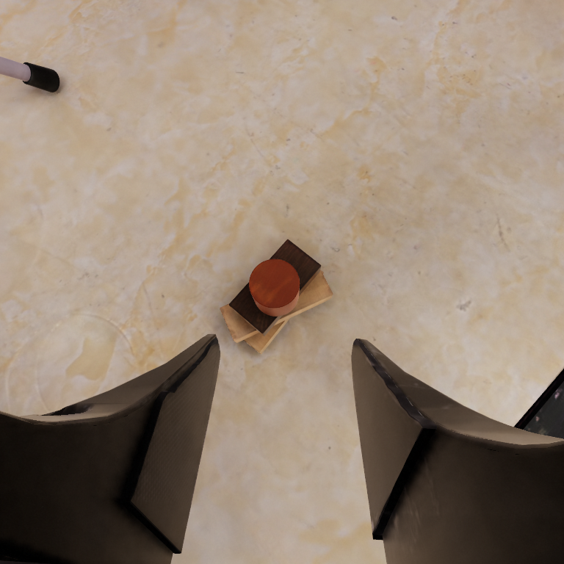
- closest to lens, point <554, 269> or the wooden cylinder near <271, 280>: The wooden cylinder near <271, 280>
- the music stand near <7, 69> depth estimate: 12 inches
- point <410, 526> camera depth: 3 inches
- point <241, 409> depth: 11 inches
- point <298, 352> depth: 11 inches
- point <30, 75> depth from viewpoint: 13 inches
